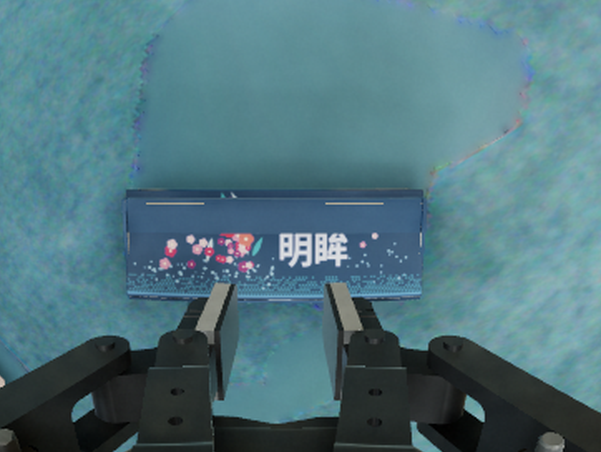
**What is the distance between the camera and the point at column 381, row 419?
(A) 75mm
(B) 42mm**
A

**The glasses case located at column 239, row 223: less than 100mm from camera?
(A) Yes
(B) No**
B

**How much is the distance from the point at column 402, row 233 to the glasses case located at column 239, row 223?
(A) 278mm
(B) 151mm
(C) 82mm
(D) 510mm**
C

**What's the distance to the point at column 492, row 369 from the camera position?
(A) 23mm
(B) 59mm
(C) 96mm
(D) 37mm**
C

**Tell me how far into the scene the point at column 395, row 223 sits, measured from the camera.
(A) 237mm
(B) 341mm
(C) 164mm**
A

